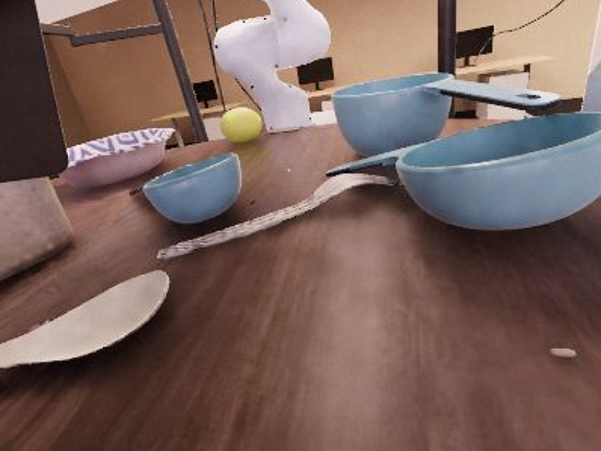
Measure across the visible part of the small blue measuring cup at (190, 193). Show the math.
Physical size ≈ 5.4 cm
Edges: (154, 206), (241, 177)
Size in pixels = √((241 − 154)² + (206 − 177)²) = 92 px
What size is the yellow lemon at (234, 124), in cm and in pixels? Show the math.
Physical size ≈ 5.5 cm
Edges: (218, 124), (260, 124)
Size in pixels = 260 − 218 = 42 px
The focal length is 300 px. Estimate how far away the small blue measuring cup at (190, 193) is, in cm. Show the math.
Distance from the camera = focal length × physical size / size in pixels = 300 × 5.4 / 92 = 17.6 cm
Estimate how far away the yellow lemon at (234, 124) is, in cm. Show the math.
Distance from the camera = focal length × physical size / size in pixels = 300 × 5.5 / 42 = 39.3 cm
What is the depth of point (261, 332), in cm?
10.5
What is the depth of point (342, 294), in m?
0.12
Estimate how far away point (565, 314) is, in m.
0.09
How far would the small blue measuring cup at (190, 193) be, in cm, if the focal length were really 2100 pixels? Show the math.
Distance from the camera = focal length × physical size / size in pixels = 2100 × 5.4 / 92 = 123.3 cm
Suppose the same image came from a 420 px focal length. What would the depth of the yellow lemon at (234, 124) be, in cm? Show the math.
Distance from the camera = focal length × physical size / size in pixels = 420 × 5.5 / 42 = 55.0 cm
